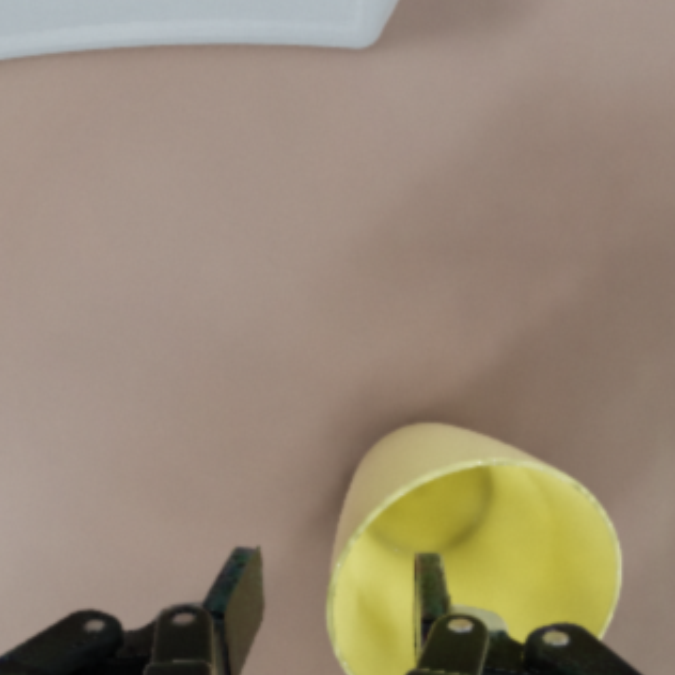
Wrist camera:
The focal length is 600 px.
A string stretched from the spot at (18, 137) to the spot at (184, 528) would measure 6.5 inches.
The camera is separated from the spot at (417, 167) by 8.3 inches.
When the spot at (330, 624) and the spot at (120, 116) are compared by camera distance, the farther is the spot at (120, 116).
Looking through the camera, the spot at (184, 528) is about 8.6 inches away.
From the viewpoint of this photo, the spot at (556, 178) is 8.4 inches away.
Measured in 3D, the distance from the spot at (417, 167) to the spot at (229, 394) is 4.2 inches.
